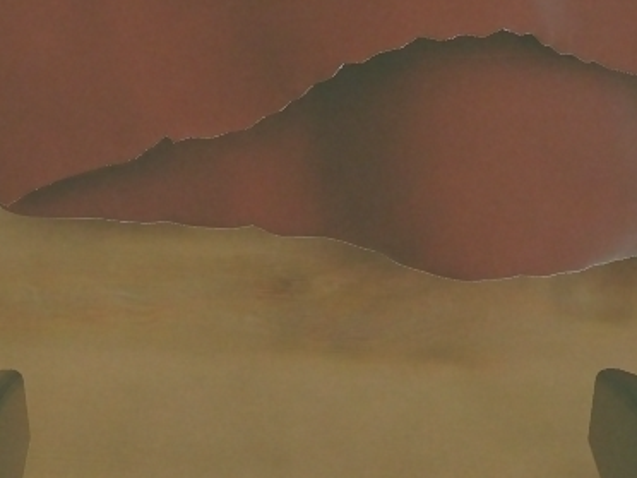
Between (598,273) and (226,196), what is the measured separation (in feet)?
0.286

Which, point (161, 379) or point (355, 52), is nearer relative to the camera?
point (355, 52)

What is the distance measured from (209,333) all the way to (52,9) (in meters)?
0.081

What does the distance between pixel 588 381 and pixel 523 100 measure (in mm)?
85

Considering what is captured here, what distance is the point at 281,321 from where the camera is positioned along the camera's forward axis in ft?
0.812

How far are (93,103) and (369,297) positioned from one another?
0.079 meters

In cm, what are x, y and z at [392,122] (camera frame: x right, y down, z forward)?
(1.4, -2.2, 20.4)

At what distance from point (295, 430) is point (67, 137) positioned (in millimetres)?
93

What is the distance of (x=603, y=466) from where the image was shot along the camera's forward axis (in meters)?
0.149

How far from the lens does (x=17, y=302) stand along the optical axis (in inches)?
9.59

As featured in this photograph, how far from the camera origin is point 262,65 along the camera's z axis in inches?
7.88

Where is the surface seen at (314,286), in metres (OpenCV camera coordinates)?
(-0.001, 0.011, 0.246)

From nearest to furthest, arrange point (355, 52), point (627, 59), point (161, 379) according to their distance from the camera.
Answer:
point (355, 52) < point (627, 59) < point (161, 379)

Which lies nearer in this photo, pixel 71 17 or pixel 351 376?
pixel 71 17

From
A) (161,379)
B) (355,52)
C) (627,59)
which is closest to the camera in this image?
(355,52)

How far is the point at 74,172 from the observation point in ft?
0.673

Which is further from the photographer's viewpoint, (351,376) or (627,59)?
(351,376)

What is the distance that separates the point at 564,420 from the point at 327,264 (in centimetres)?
6.9

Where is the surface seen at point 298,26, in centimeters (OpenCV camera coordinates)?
(-0.4, -3.8, 19.1)

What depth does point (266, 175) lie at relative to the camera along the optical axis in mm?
229

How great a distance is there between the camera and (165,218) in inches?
9.04

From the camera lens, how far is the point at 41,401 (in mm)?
250

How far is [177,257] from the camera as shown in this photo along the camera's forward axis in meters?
0.242
